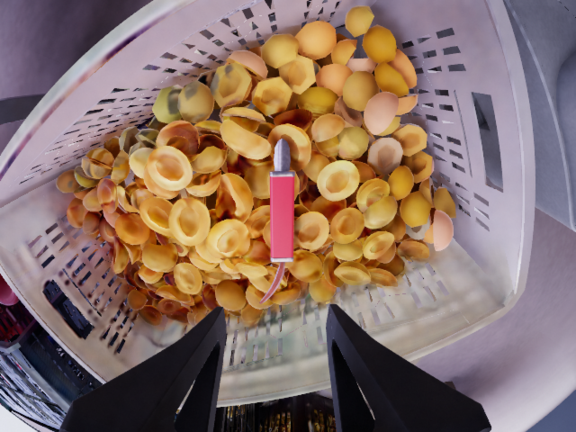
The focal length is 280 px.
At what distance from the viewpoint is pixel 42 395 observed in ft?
0.77

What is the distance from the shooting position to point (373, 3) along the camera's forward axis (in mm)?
238

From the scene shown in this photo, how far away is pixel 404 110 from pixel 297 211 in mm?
162

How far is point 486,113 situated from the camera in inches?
10.71

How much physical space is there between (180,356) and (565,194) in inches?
14.60

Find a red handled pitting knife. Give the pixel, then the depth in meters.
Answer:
(282,238), 0.280 meters

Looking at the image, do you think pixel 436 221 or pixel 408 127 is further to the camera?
pixel 408 127

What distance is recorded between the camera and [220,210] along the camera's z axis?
292 millimetres

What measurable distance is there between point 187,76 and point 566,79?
389 mm

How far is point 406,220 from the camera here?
31.1 centimetres

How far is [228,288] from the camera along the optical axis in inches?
14.02

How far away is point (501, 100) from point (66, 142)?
1.281 ft

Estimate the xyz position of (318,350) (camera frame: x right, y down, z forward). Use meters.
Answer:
(0.034, 0.153, 0.287)

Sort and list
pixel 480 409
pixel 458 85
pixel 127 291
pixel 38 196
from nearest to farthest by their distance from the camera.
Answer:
pixel 480 409 < pixel 458 85 < pixel 38 196 < pixel 127 291

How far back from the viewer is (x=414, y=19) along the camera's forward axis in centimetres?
19.6

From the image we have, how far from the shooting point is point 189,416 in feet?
0.25

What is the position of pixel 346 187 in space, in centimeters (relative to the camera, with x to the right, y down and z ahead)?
(6.2, -3.0, 28.2)

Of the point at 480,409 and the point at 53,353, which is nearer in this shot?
the point at 480,409
